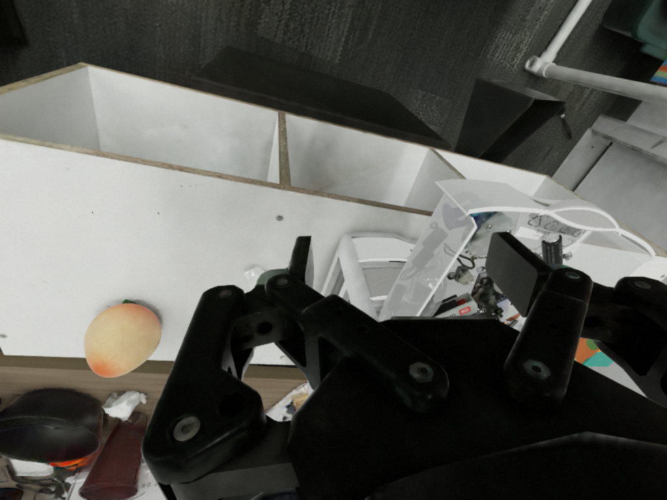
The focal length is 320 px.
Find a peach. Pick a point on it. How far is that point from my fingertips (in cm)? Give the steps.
Where the fingertips would meet: pixel (395, 239), depth ≈ 16.9 cm
Peach: pixel (127, 337), depth ≈ 34.6 cm
Forward = object depth - fingertip depth = 34.6 - 16.9 = 17.7 cm
Right of the fingertips ≈ -25.3 cm
Down from the fingertips ≈ 9.9 cm
Straight-line distance = √(forward² + right² + down²) = √(17.7² + (-25.3)² + 9.9²) = 32.4 cm
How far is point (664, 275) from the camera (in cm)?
50.7
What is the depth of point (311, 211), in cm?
35.0
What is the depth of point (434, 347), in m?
0.086
